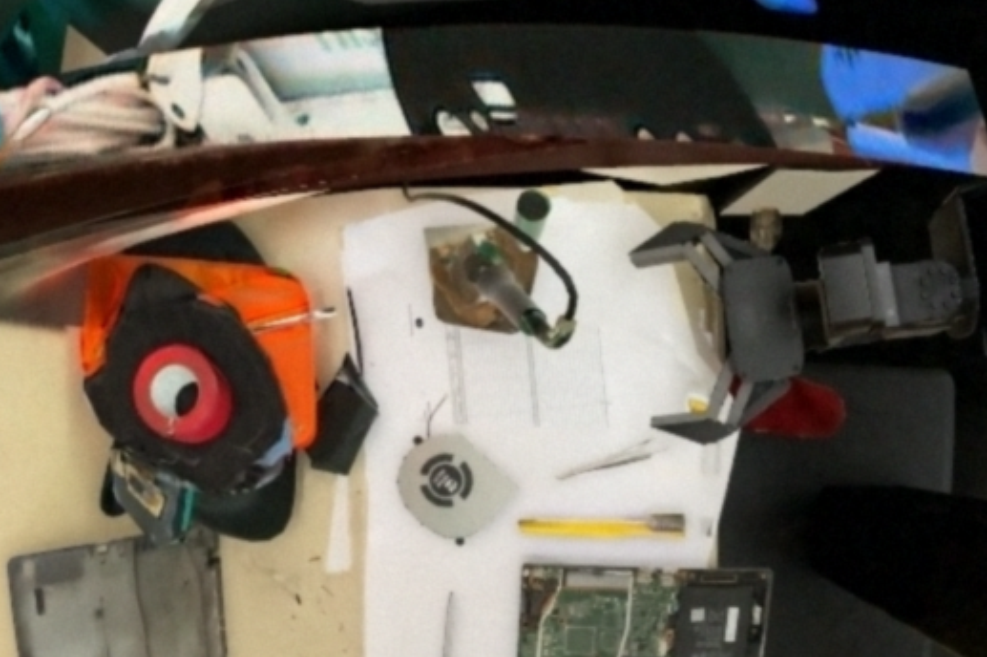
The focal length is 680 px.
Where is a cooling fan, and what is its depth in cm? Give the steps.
Pixel: (440, 478)
Edges: (416, 436), (484, 526)
Size in the image = √((484 − 416)² + (526 − 436)²) = 113 px
True size ≈ 9.6 cm
Distance from the camera = focal length × true size / size in the image = 680 × 9.6 / 113 = 57.8 cm
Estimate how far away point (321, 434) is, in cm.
56.3
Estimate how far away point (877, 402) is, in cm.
101.2
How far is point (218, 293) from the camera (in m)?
0.496
